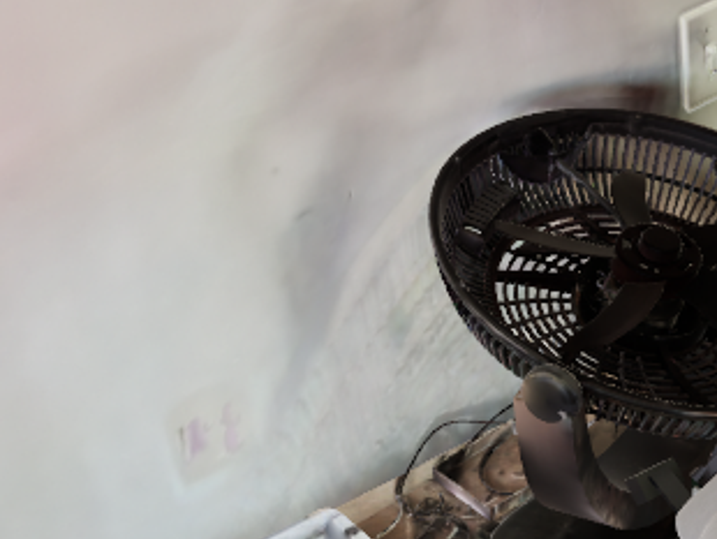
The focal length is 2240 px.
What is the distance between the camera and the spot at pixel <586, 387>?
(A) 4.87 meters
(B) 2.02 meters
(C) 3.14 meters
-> B
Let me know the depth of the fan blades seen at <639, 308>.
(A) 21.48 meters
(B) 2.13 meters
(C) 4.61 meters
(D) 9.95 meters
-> B
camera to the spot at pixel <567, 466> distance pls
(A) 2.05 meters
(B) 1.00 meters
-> A
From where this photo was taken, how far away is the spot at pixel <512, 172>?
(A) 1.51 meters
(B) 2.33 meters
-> B
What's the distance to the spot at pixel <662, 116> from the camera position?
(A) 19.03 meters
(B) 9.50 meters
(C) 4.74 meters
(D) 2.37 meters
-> D
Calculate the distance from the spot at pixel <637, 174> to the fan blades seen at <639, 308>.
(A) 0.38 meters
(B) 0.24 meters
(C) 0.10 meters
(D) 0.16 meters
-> B
